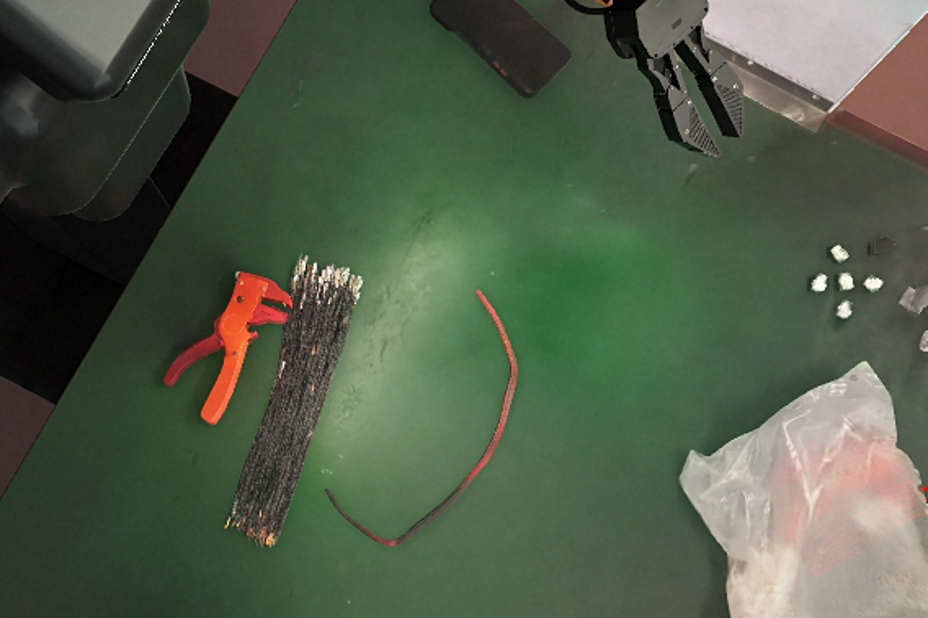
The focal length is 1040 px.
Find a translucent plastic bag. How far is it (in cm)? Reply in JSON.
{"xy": [832, 545], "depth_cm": 108.2}
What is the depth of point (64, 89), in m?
0.649
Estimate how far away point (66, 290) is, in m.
1.638
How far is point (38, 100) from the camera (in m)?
0.717
